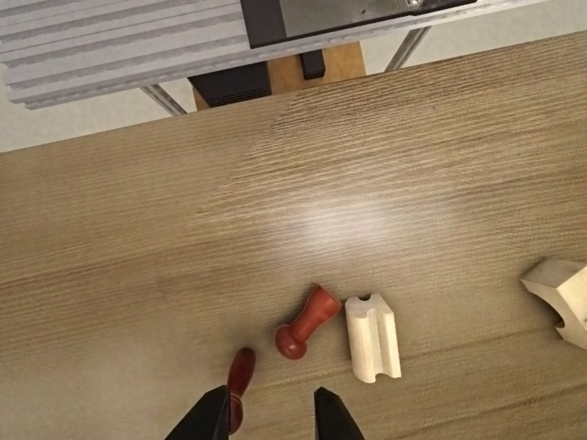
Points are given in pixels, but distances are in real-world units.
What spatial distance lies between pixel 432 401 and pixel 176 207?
26.4 cm

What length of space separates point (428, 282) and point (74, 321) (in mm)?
291

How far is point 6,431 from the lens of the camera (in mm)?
215

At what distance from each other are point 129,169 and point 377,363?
0.800ft

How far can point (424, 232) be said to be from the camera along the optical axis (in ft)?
0.705

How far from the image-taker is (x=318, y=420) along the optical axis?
0.103m

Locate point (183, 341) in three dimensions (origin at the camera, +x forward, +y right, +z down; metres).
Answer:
(0.215, -0.090, 0.099)

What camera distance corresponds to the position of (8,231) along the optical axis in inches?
8.39

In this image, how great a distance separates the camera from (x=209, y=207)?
8.41 inches

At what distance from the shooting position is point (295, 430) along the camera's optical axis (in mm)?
216

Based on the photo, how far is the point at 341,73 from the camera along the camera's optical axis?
29.81 inches

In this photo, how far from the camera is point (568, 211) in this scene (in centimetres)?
21.5

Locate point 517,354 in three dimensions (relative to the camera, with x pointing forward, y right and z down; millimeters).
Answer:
(217, 185, 111)

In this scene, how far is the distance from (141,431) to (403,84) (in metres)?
0.355
